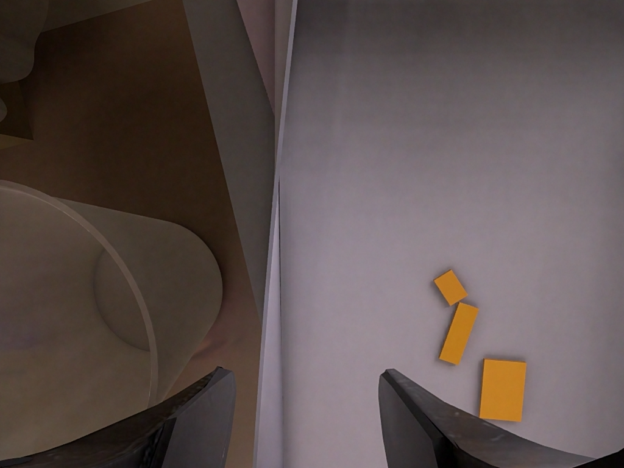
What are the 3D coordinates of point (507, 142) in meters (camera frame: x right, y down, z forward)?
(0.097, -0.046, 0.215)

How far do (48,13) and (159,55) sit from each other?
0.571 ft

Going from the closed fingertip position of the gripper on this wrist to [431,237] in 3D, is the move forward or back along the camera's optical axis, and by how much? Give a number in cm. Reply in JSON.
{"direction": "forward", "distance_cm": 9.2}

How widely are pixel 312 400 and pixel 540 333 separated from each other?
0.405ft

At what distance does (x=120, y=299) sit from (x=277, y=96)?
65.8 centimetres

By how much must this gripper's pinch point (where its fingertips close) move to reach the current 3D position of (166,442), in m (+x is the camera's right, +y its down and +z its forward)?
(-0.024, -0.003, -0.053)

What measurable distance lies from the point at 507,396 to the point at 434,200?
0.11 meters

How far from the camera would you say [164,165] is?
0.73 m

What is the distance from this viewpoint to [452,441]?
0.233 ft

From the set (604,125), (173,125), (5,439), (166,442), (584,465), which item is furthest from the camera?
(173,125)

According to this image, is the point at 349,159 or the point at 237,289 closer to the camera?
the point at 349,159

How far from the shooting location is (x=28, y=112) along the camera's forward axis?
74.0 cm

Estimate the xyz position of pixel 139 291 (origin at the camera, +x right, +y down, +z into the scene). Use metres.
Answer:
(-0.152, 0.051, 0.380)

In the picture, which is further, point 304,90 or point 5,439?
point 5,439

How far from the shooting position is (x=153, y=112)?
0.72 meters

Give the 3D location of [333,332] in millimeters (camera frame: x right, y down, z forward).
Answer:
(12, 52, 230)

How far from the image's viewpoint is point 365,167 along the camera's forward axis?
22.2 cm

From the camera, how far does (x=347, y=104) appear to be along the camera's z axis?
0.22 m

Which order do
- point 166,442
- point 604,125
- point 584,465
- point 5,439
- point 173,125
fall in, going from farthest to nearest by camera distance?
point 173,125 > point 5,439 > point 604,125 > point 166,442 > point 584,465

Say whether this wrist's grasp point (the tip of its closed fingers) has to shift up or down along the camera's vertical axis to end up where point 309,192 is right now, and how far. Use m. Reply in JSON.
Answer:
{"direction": "up", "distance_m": 0.062}

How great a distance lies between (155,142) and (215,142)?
0.337 ft

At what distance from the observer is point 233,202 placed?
0.770ft

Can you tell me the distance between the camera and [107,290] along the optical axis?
2.450 feet

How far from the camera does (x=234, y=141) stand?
0.762 ft

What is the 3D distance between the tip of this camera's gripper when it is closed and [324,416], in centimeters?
12.0

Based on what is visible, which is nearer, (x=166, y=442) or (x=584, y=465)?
(x=584, y=465)

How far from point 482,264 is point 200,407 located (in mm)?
170
